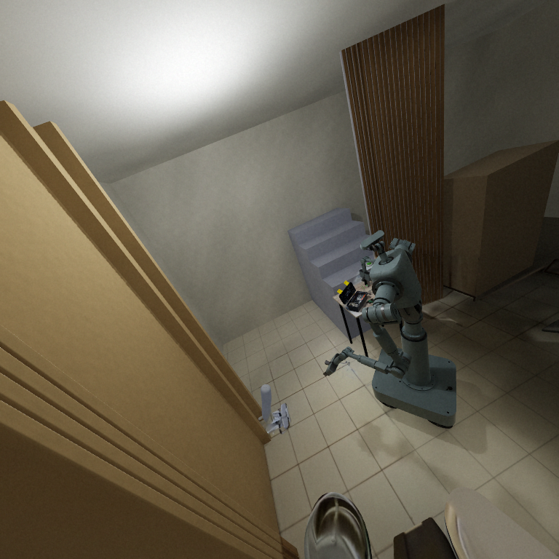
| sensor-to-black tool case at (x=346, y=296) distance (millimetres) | 2024 |
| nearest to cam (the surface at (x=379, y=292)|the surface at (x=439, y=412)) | surface at (x=379, y=292) |
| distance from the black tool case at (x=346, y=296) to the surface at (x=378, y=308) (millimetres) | 1038 |
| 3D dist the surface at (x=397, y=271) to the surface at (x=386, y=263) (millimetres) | 103 |
